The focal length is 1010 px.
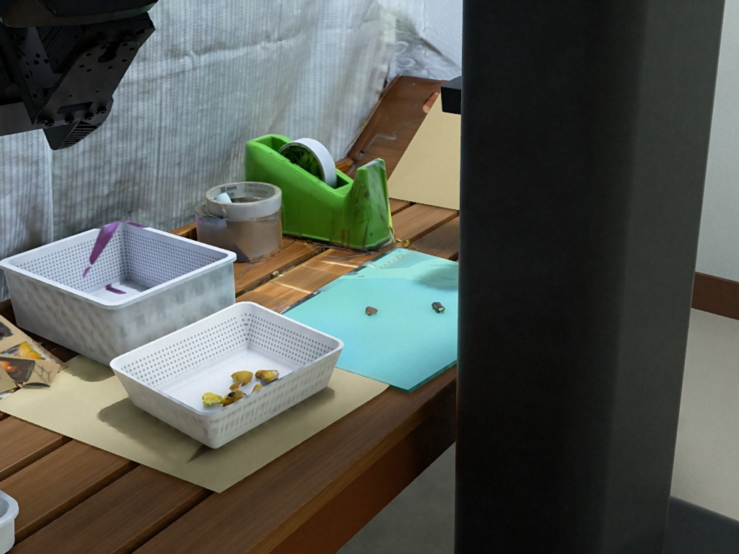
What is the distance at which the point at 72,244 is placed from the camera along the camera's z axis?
3.498ft

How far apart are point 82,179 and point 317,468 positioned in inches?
19.99

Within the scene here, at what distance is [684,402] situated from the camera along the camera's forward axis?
1754 mm

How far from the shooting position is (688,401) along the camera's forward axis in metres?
1.76

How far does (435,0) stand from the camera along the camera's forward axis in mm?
1569

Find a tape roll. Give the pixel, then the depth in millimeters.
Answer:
(260, 206), 1169 millimeters

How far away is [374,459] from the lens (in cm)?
81.5

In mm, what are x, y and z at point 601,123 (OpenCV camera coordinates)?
(153, -101, 667)

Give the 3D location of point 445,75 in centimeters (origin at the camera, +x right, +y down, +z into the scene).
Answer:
(12.4, -32.8, 164.0)

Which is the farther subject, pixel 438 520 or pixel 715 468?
pixel 715 468

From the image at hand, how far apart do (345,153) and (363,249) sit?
361 millimetres

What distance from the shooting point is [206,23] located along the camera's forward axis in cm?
117.7

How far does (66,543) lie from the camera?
700 mm

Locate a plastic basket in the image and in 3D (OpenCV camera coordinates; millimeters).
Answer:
[265,340], at (-97, 59, 940)

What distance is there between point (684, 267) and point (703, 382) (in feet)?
3.59

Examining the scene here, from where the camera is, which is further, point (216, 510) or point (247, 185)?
point (247, 185)

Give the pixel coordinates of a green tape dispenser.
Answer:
[351, 206]

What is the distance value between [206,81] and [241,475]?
59.3 centimetres

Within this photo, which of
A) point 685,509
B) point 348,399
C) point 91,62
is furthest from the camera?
point 685,509

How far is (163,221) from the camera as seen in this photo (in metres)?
1.24
